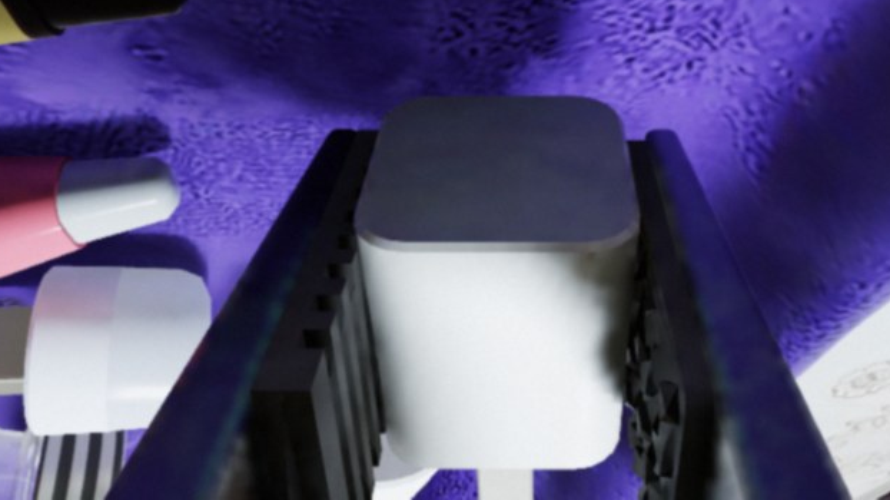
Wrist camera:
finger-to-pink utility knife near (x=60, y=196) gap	0.05 m
